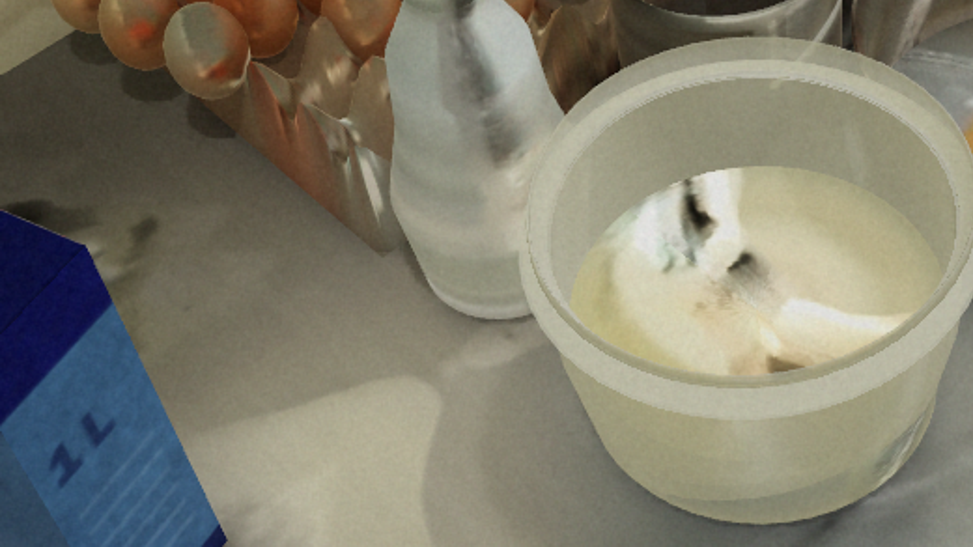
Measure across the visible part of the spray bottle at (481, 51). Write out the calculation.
Physical span ≈ 6.2 cm
Edge pixels: (386, 64), (533, 44)
Span in pixels = √((533 - 386)² + (64 - 44)²) = 148 px
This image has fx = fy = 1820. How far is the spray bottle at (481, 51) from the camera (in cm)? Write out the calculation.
Distance from the camera = focal length · physical span / span in pixels = 1820 · 6.2 / 148 = 76.2 cm
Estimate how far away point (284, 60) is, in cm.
93.6
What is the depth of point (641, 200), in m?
0.81
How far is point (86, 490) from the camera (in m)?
0.68
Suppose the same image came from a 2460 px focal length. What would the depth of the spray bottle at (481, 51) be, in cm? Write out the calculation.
Distance from the camera = focal length · physical span / span in pixels = 2460 · 6.2 / 148 = 103.1 cm
